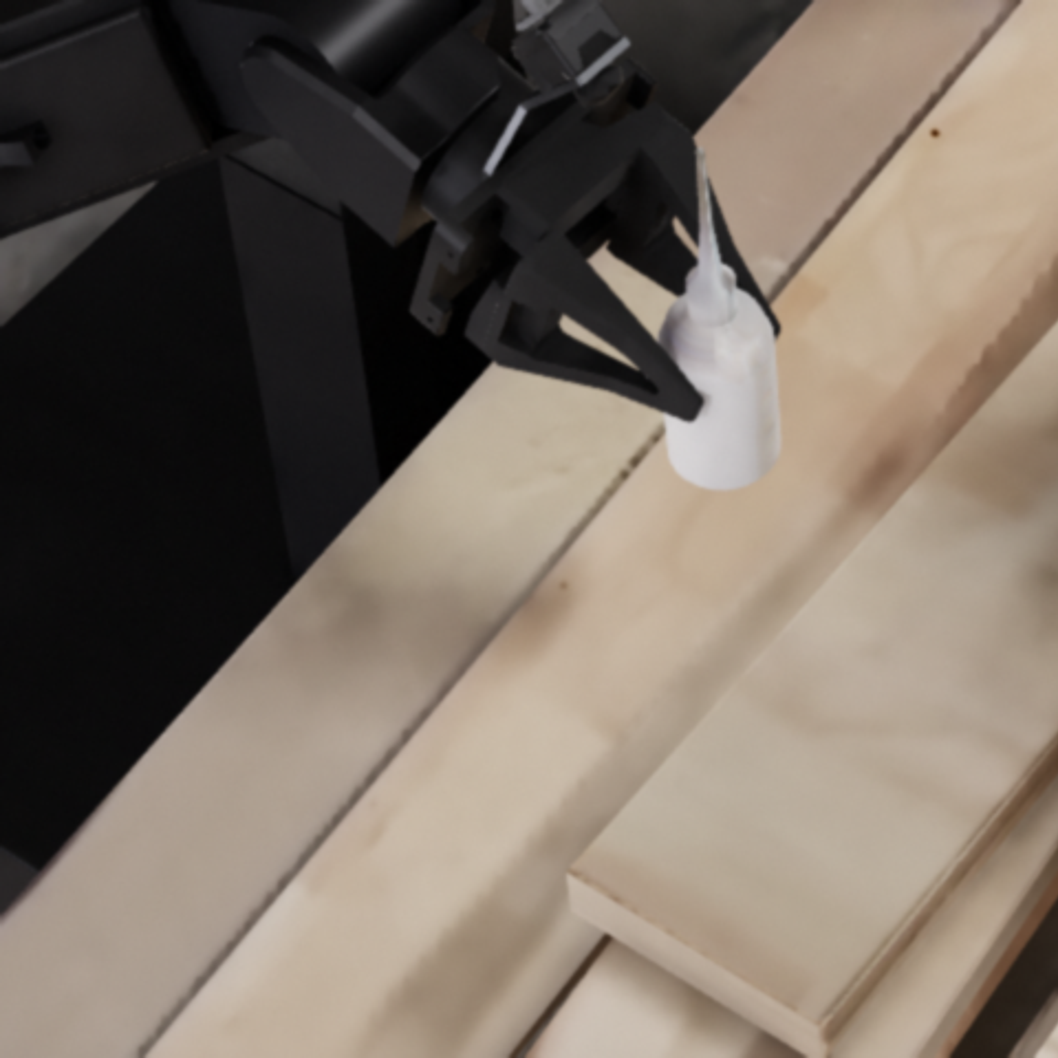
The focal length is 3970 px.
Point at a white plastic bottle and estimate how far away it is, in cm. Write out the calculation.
Pixel: (732, 369)
Edge pixels: (663, 323), (764, 314)
Size in the image = sqrt((764 - 663)^2 + (323 - 314)^2) = 101 px
Actual size: about 3.4 cm
Distance = focal length * actual size / size in the image = 3970 * 3.4 / 101 = 133.6 cm
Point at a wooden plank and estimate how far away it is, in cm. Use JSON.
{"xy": [1039, 505], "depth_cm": 137.7}
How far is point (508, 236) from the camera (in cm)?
134.0
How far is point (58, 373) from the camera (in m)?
2.33
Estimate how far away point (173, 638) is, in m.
2.21
